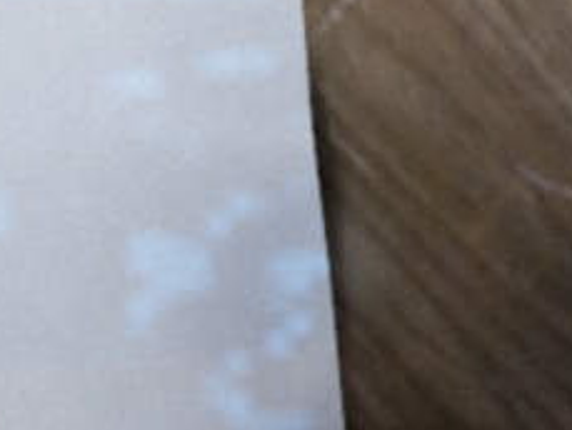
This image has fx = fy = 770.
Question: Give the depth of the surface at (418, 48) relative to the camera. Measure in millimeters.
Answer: 149 millimeters

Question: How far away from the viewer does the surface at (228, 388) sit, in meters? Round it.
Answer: 0.16 meters

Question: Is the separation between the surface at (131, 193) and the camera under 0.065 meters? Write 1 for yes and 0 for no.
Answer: 0

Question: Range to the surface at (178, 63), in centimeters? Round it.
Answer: 15 centimeters

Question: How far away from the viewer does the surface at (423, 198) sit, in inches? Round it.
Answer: 6 inches

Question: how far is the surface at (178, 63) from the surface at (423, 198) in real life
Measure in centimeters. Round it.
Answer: 5 centimeters

